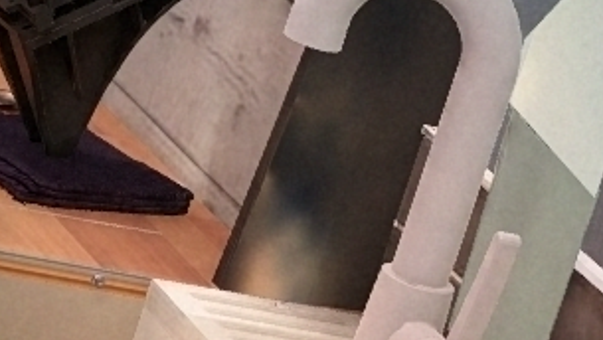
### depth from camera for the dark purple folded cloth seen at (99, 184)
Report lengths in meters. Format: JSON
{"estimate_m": 2.49}

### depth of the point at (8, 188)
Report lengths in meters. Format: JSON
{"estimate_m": 2.47}

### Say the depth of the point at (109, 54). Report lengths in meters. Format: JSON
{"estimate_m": 2.50}

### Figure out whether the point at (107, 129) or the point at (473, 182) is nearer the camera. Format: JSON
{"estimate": "point at (473, 182)"}

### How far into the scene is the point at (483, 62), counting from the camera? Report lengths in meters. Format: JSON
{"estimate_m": 2.24}

